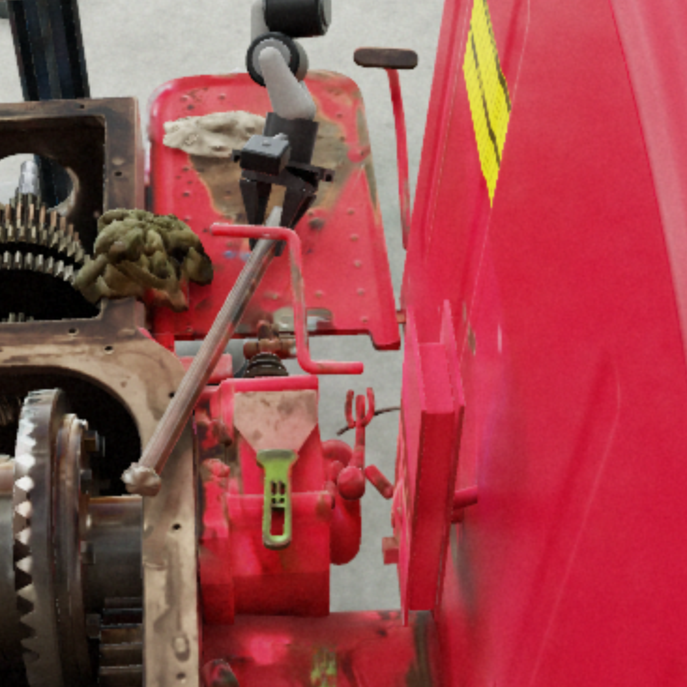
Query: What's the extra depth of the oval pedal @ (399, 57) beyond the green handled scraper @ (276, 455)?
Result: 37cm
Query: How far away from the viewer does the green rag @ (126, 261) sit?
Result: 168cm
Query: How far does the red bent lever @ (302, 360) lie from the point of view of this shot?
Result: 160cm
